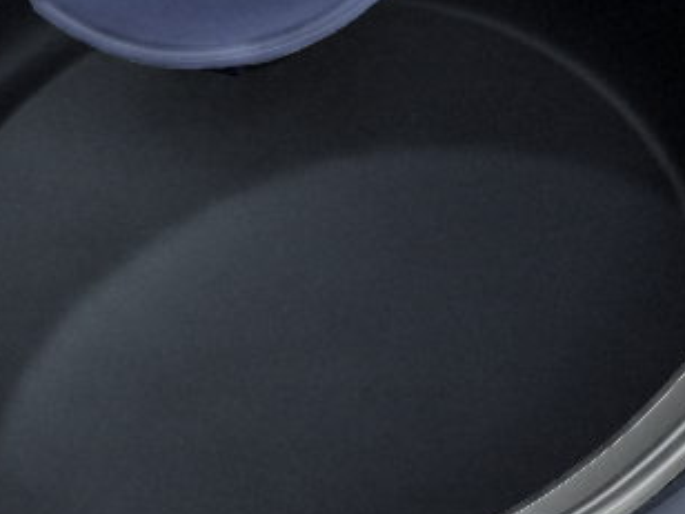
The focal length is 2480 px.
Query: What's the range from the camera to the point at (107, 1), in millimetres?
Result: 305
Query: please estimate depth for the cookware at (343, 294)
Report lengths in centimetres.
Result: 31.6
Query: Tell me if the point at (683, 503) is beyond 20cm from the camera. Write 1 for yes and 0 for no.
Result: 1
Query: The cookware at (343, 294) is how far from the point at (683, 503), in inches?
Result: 2.7
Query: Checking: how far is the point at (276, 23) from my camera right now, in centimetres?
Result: 29.9
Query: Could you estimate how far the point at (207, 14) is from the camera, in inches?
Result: 12.1
